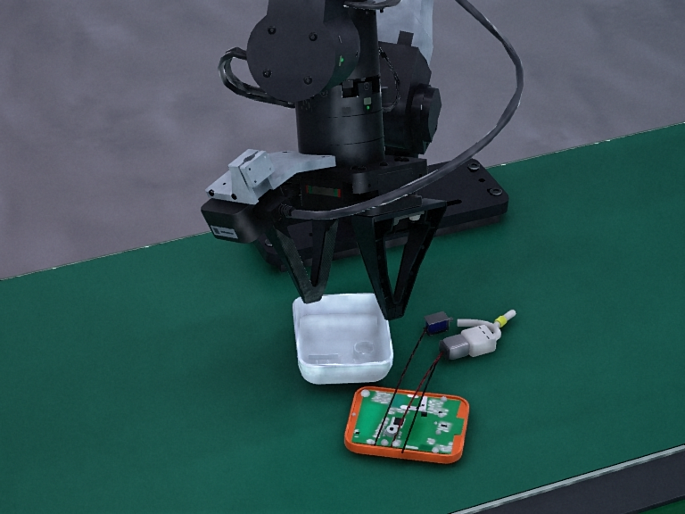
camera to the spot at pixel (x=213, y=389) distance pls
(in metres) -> The picture puts the spot at pixel (x=213, y=389) at a depth of 1.29 metres.
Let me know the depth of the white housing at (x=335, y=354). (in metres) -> In this image, the depth of the white housing at (x=335, y=354) is roughly 1.31 metres.
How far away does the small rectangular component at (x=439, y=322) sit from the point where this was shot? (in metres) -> The small rectangular component at (x=439, y=322) appears at a camera distance of 1.34 metres.
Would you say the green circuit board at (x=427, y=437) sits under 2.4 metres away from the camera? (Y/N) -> Y
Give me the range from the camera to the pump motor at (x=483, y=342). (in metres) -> Seen from the camera, the pump motor at (x=483, y=342) lies at a depth of 1.32 metres.
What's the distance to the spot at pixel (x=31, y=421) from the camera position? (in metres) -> Measured from the camera, the spot at pixel (x=31, y=421) is 1.26 metres away.
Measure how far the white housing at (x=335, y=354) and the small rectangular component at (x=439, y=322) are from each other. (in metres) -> Straight-line distance, the white housing at (x=335, y=354) to the small rectangular component at (x=439, y=322): 0.08 metres.
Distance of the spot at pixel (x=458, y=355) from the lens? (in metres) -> Relative to the camera, the spot at pixel (x=458, y=355) sits at a depth of 1.31 metres.
